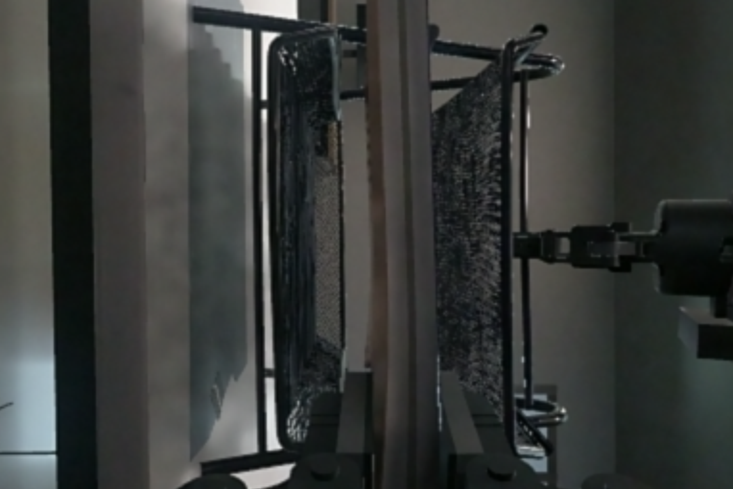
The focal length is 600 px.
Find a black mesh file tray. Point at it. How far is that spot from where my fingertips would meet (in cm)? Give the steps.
Where the fingertips would meet: pixel (400, 422), depth ≈ 14.2 cm
Black mesh file tray: pixel (290, 125), depth ≈ 41.5 cm
Ahead = object depth - fingertip depth = 41.5 - 14.2 = 27.3 cm
Right of the fingertips ≈ -6.1 cm
Down from the fingertips ≈ -12.8 cm
Total distance = sqrt(ahead^2 + right^2 + down^2) = sqrt(27.3^2 + (-6.1)^2 + (-12.8)^2) = 30.8 cm
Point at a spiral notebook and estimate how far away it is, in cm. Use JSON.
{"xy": [409, 254], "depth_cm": 12.0}
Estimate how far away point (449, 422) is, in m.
0.120
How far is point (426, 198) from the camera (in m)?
0.119
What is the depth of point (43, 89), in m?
1.637
